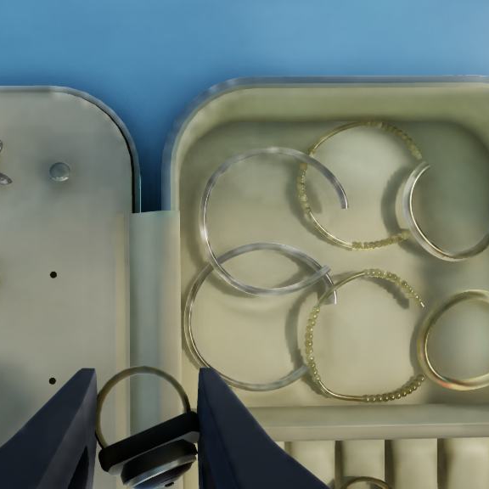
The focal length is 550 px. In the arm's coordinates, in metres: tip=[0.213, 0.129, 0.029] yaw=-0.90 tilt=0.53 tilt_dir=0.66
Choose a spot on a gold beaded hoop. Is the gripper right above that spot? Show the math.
Gold beaded hoop: pixel (301, 181)
Going straight down, the gripper lands at: (150, 367)
Error right in the image ≈ 0.045 m
Error up in the image ≈ 0.052 m
Image right, in the arm's axes = (cos(yaw), sin(yaw)) = (cos(-0.90), sin(-0.90)) = (0.622, -0.783)
Image up, in the arm's axes = (-sin(yaw), cos(yaw)) = (0.783, 0.622)
Move = error right · image right + error up · image up = 0.045 · (0.622, -0.783) + 0.052 · (0.783, 0.622) = (0.069, -0.003) m
Goal = tip + move = (0.213, 0.129) + (0.069, -0.003) = (0.282, 0.126) m
Length of the move = √(0.069² + (-0.003)²) = 0.069 m
Lined up (within 0.02 m)? 0.069 ≥ 0.02, so no
